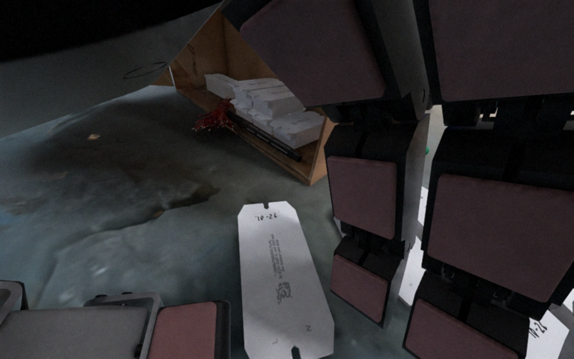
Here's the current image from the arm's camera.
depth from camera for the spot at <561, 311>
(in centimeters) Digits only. 10.4
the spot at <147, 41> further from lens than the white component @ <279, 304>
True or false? False.
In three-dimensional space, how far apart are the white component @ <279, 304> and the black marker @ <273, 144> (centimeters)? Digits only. 16.7
